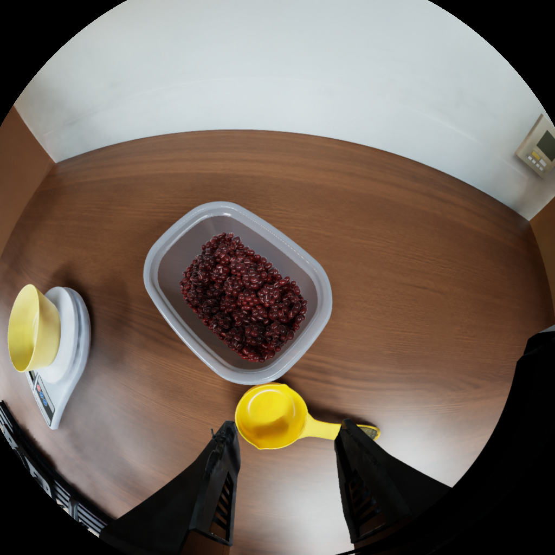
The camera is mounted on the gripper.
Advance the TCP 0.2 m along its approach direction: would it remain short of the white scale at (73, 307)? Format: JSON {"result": false}
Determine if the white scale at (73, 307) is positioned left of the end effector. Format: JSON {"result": true}
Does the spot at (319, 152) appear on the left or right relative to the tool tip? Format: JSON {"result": "right"}
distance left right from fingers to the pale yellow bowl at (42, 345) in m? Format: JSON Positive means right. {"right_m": -0.281}
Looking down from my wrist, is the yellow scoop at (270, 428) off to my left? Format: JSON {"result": true}
